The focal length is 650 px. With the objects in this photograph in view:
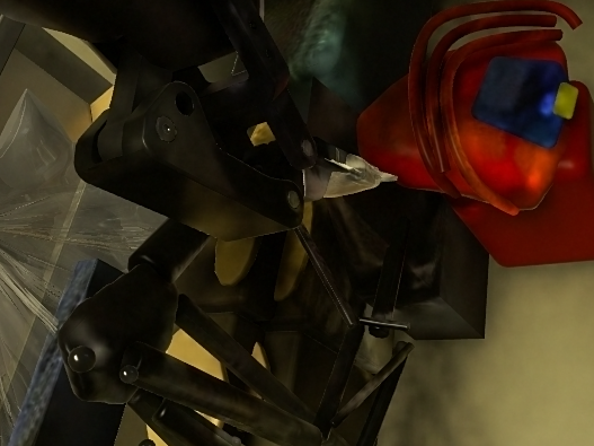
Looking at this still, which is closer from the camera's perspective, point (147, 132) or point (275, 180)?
point (147, 132)

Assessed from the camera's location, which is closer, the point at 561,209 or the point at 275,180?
the point at 275,180

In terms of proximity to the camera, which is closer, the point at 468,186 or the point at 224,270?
the point at 468,186

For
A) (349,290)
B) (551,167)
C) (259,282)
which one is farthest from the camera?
(349,290)

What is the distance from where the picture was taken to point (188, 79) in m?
0.194

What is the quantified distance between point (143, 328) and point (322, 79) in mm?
237

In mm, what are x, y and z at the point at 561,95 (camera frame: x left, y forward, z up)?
(-115, 279, 55)

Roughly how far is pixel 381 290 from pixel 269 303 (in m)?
0.065

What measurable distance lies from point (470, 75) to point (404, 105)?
0.111 feet

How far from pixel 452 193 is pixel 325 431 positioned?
11.7 centimetres

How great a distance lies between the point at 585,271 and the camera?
1.167 ft

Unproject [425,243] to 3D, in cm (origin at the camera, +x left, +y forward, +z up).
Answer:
(-6.5, 32.7, -1.0)

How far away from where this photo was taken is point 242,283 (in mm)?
327

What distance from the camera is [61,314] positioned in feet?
1.091

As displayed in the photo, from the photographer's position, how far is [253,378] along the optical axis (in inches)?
9.83

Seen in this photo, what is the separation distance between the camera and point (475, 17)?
49.7cm

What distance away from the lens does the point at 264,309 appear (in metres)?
0.334

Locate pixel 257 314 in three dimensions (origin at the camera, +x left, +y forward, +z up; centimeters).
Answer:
(2.0, 33.5, -4.7)

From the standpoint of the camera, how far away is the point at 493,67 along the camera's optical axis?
28.8 centimetres

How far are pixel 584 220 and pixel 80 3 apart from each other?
0.258 m

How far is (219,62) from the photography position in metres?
0.476

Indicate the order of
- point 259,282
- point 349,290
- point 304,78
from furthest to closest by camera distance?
1. point 304,78
2. point 349,290
3. point 259,282

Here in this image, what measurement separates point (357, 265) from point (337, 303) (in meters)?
0.040
